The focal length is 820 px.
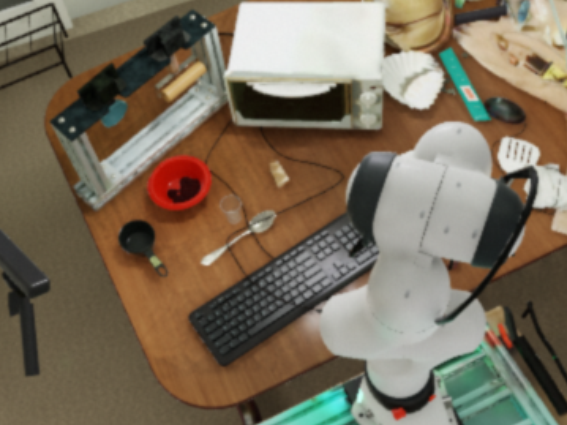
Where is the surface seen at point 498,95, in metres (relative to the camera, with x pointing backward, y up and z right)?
(-1.988, 0.278, 0.510)

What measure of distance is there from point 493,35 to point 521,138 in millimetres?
315

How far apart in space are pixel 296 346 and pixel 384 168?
0.774m

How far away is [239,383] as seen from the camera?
5.464 ft

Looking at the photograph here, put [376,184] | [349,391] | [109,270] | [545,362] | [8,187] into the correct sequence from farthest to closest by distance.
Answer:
1. [8,187]
2. [545,362]
3. [109,270]
4. [349,391]
5. [376,184]

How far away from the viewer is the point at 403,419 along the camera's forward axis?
1.467 m

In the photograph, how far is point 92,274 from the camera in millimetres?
2694

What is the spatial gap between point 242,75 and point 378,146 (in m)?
0.367

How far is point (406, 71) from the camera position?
203.5 centimetres

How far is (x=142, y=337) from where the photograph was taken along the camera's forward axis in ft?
5.698

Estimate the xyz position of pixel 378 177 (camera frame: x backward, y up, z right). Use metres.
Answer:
(-0.999, 0.042, 0.114)

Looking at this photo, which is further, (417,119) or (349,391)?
(417,119)

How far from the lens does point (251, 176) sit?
6.330 ft

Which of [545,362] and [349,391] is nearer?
[349,391]

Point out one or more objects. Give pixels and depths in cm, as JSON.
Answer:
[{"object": "white crumpled bag", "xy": [545, 184], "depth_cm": 182.2}, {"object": "white toaster oven", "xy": [343, 70], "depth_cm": 181.1}, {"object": "red bowl", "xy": [179, 169], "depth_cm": 192.9}, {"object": "straw hat", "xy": [409, 24], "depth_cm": 205.0}, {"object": "black keyboard", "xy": [310, 275], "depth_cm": 175.8}]

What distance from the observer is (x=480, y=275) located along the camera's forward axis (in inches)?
68.74

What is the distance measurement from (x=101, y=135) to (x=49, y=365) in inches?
34.91

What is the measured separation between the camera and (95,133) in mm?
2039
